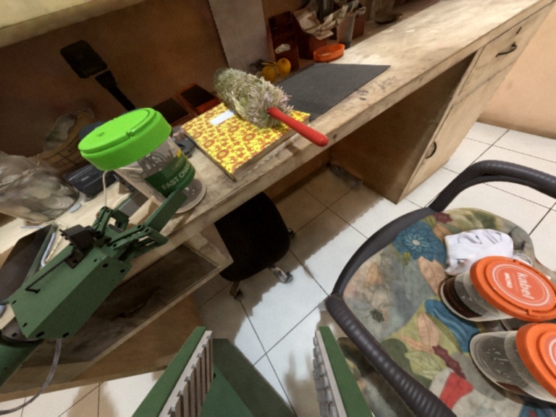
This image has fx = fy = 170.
Relative to the gripper's fingertips, the yellow patterned notebook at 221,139 is positioned 12.5 cm left, 20.8 cm up and 33.7 cm forward.
From the end effector fingertips to the spot at 409,391 it is 31.3 cm.
The TCP, moving up or down in the tool frame to center on the spot at 216,207, needs to go 5.3 cm up.
In the photo, the spot at 161,119 is found to the left of the gripper.
